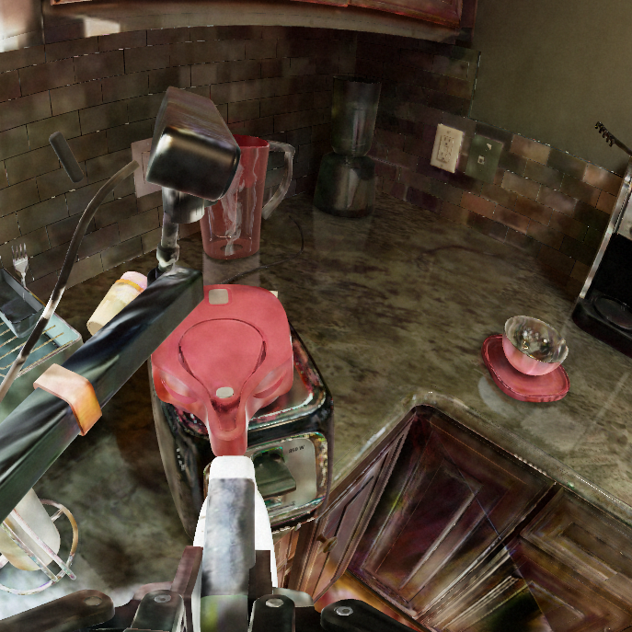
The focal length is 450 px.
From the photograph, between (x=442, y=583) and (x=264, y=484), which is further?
(x=442, y=583)

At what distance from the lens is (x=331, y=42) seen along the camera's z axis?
1.05 meters

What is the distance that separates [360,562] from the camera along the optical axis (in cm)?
111.1

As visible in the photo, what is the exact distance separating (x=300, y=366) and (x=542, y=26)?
3.226 feet

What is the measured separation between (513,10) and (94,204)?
109.1 cm

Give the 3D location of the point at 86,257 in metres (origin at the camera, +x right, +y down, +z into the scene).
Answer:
(-0.446, -0.120, 0.801)

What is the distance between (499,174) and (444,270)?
1.096 ft

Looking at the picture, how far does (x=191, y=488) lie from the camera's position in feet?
1.22

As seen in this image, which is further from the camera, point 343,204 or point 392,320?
point 343,204

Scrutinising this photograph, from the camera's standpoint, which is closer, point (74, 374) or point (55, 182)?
point (74, 374)

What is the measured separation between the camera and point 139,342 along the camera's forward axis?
24.0cm

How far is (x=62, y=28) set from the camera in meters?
0.34

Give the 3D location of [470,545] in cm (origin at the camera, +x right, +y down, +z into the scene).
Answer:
(32.0, 45.0, 78.9)

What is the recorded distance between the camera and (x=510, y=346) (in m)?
0.68

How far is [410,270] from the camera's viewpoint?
95.8 cm

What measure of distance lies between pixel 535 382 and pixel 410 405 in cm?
23.4

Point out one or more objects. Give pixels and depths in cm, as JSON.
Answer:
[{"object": "blender", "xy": [338, 191], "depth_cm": 110.6}, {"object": "bowl", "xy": [547, 357], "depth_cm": 72.6}]

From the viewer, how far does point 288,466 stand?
0.40 meters
